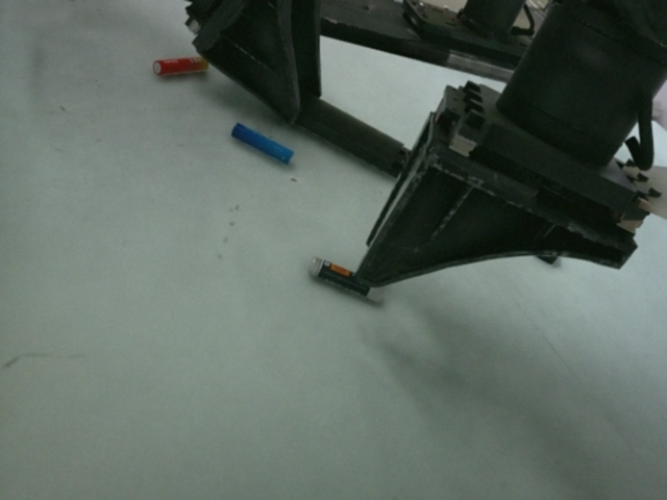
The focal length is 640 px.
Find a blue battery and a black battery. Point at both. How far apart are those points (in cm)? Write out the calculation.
Blue battery: at (265, 148), depth ≈ 42.0 cm
Black battery: at (341, 275), depth ≈ 34.7 cm
Difference in the image plane ≈ 9.5 cm
Depth difference = 42.0 − 34.7 = 7.3 cm
Distance = √(difference in the image plane² + depth difference²) = √(9.5² + 7.3²) = 12.0 cm
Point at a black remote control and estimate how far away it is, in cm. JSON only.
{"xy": [332, 120], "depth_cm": 46.6}
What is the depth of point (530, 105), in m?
0.27
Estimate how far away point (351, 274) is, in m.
0.35
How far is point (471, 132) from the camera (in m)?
0.25
